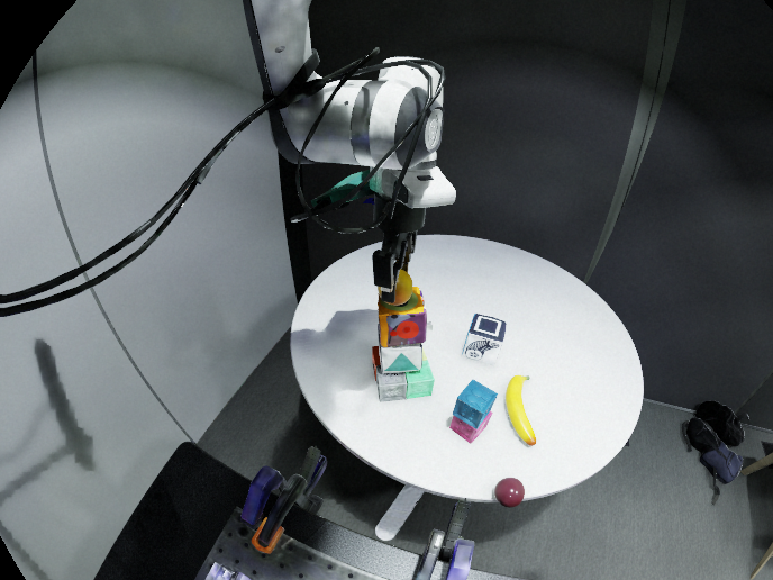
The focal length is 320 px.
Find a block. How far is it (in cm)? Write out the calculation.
Pixel: (479, 333)
Opposite edges: (477, 360), (492, 317)
Apparent size = sqrt((492 - 477)^2 + (360 - 317)^2) = 46 px
True size ≈ 10.6 cm
Depth = focal length * true size / apparent size = 320 * 10.6 / 46 = 73.7 cm
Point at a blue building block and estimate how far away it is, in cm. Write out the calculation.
Pixel: (474, 411)
Opposite edges: (463, 421), (485, 385)
Apparent size = sqrt((485 - 463)^2 + (421 - 385)^2) = 42 px
True size ≈ 7.5 cm
Depth = focal length * true size / apparent size = 320 * 7.5 / 42 = 57.1 cm
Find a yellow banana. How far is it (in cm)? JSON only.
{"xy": [510, 398], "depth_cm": 63.3}
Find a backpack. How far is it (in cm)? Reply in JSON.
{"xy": [708, 455], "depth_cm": 122.5}
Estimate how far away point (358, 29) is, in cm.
93.3
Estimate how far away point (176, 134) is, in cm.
71.3
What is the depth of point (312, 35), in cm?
98.0
